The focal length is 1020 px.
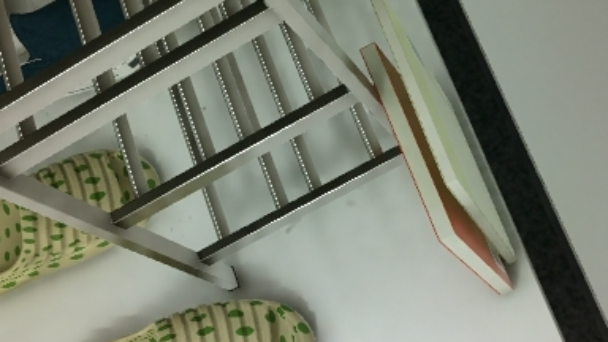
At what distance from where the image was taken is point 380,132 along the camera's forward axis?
942mm

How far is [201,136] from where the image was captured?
0.76 m

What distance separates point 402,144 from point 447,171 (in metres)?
0.06

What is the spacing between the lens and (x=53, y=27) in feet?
3.40

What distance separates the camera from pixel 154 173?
3.314 ft

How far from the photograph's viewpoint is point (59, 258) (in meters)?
1.00

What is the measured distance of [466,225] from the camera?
0.75m

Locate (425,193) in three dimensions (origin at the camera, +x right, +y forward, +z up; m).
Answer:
(0.082, 0.692, -0.016)

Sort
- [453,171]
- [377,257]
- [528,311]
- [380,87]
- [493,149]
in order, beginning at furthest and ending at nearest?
[493,149]
[377,257]
[528,311]
[380,87]
[453,171]

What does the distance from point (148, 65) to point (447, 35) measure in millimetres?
1234

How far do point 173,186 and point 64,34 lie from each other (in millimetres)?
359

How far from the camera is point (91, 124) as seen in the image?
0.63m

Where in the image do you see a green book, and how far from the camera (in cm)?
[412, 67], 69.7 cm

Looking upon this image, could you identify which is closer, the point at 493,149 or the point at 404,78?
the point at 404,78

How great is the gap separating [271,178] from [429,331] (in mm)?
189

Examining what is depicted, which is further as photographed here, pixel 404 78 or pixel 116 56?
pixel 404 78

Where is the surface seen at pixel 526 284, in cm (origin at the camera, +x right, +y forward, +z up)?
(18.6, 85.0, -9.4)

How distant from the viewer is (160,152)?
3.384 ft
